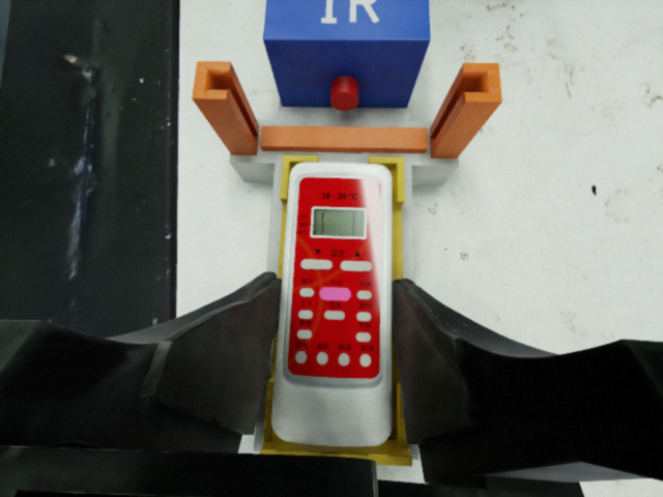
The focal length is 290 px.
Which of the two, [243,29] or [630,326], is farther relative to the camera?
[243,29]

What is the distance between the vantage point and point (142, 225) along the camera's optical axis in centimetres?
20.6

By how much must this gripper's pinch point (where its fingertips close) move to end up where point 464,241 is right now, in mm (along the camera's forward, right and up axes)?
(56, 87, 17)

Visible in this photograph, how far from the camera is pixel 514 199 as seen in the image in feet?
0.664

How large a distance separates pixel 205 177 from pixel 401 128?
5.48 inches

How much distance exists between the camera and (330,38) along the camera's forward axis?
5.46 inches

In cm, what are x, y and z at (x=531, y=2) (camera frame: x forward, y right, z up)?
(23.4, 16.1, 19.7)

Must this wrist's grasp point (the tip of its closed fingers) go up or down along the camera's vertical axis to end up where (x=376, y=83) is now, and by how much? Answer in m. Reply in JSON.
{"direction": "up", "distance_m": 0.105}

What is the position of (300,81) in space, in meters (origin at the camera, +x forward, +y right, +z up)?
(0.165, -0.017, 0.094)

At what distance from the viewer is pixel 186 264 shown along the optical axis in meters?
0.199

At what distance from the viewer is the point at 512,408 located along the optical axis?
5.3 centimetres

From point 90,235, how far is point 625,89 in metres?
0.402

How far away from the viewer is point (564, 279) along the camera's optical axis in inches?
7.52

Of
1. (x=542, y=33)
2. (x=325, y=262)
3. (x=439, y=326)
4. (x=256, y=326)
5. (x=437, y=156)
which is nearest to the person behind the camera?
(x=439, y=326)

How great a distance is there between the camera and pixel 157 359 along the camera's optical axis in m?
0.055

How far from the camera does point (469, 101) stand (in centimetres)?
12.8

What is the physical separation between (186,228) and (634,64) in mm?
353

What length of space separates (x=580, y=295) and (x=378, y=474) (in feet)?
0.554

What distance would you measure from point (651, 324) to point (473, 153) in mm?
155

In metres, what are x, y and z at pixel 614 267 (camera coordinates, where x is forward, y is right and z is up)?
(0.192, 0.186, -0.013)

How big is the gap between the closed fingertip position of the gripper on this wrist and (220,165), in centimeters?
13.2

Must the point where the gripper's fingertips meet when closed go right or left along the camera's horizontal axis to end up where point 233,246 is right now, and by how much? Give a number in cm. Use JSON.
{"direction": "left", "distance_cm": 7.0}

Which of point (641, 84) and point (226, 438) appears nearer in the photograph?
point (226, 438)

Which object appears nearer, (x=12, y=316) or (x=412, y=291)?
(x=412, y=291)

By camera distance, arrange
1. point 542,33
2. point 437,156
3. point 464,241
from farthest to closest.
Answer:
1. point 542,33
2. point 464,241
3. point 437,156

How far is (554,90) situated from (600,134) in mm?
45

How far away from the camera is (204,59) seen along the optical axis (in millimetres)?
231
